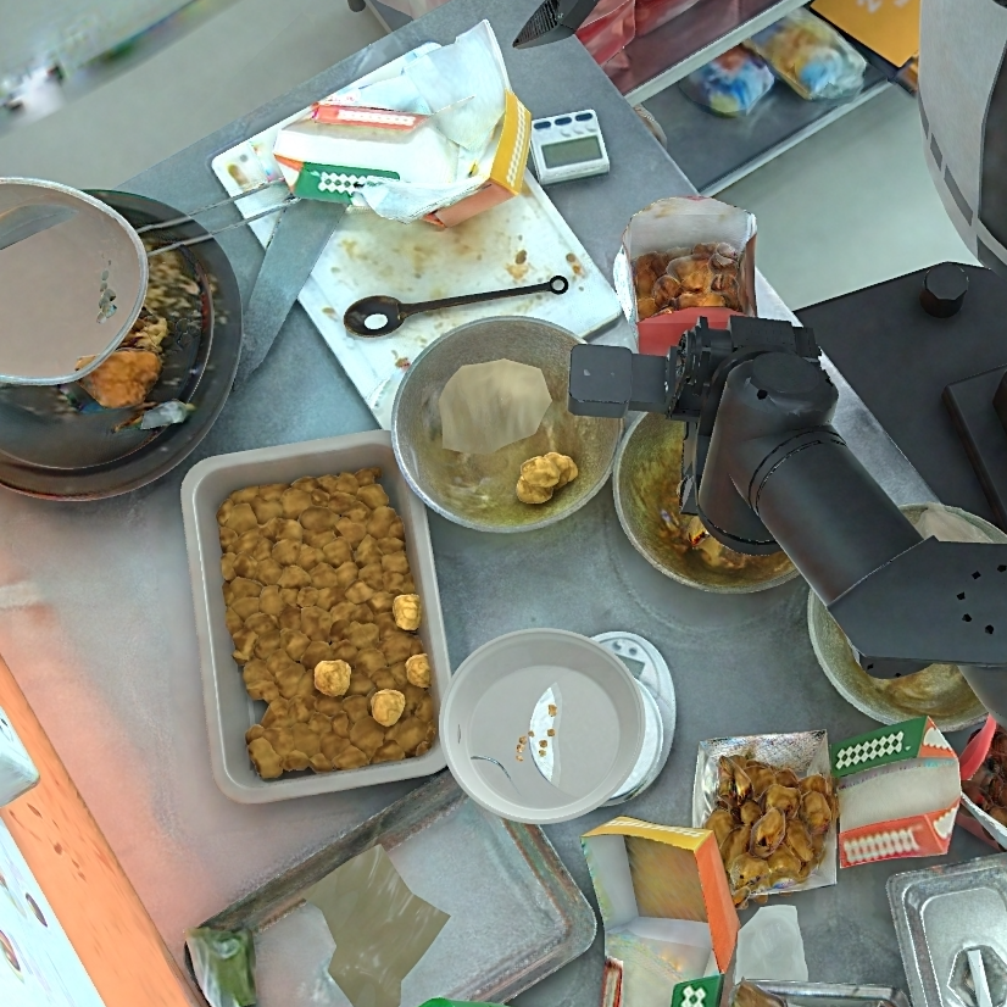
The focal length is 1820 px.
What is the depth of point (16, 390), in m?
1.60
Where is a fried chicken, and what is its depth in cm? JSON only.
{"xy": [771, 844], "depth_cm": 143.9}
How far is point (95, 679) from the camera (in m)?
1.56
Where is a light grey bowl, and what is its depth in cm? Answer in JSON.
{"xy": [593, 713], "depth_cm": 150.0}
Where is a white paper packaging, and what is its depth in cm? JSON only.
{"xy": [450, 77], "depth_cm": 166.7}
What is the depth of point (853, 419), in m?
1.63
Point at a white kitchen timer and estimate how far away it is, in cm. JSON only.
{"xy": [556, 139], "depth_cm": 170.1}
